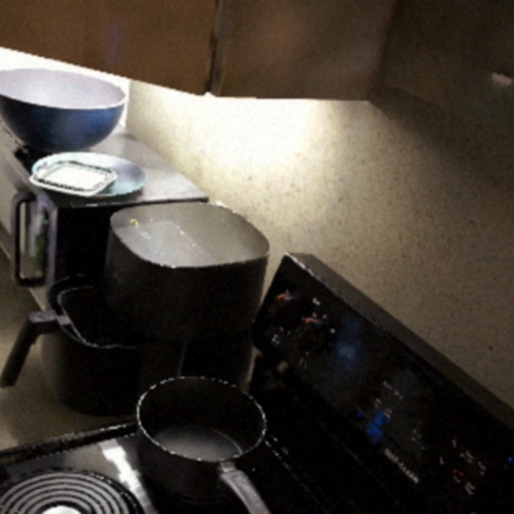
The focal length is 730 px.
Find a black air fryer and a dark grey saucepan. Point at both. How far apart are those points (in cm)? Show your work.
Black air fryer: at (153, 277), depth ≈ 119.5 cm
Dark grey saucepan: at (193, 434), depth ≈ 119.1 cm
Difference in the image plane ≈ 26.4 cm
Depth difference = 119.5 - 119.1 = 0.4 cm
Total distance = sqrt(difference in the image plane^2 + depth difference^2) = sqrt(26.4^2 + 0.4^2) = 26.4 cm
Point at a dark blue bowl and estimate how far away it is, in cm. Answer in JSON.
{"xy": [91, 113], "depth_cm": 147.0}
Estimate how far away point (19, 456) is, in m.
1.091
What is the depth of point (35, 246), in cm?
146.5
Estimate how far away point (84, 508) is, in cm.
102.3
